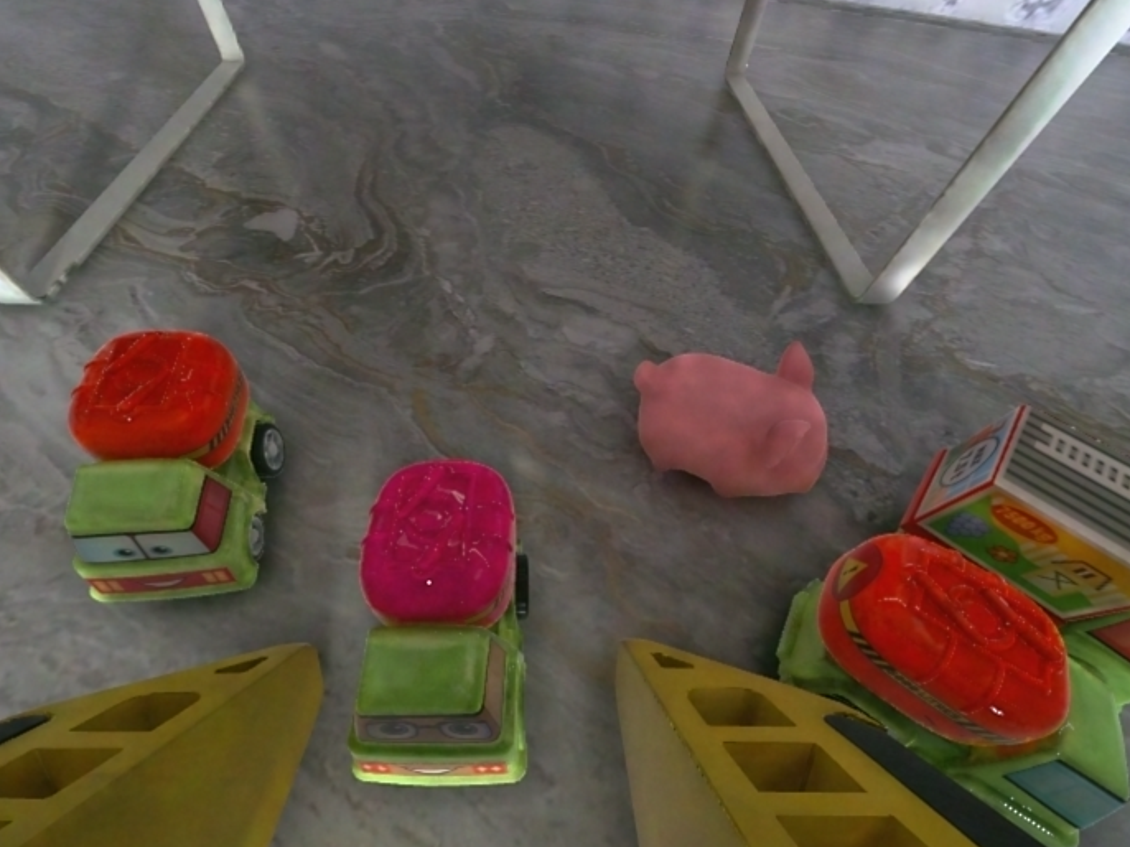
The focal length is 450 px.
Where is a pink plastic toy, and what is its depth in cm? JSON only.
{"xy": [742, 439], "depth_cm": 10.0}
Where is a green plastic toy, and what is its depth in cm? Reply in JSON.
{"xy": [440, 661], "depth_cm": 6.6}
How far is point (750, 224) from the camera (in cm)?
18.6
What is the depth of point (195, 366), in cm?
8.9
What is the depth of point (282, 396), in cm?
13.0
